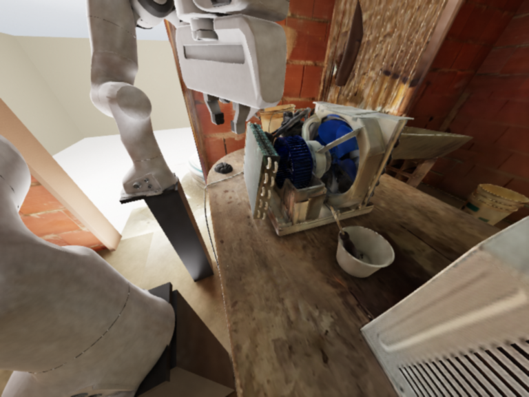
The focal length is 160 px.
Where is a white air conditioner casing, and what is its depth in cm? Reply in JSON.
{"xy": [490, 271], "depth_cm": 13.4}
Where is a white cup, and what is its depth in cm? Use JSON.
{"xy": [378, 250], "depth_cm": 40.0}
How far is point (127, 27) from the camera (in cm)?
47.0
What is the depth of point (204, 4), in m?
0.149
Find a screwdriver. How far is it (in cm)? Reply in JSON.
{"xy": [342, 236], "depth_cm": 36.8}
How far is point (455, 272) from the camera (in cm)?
15.6
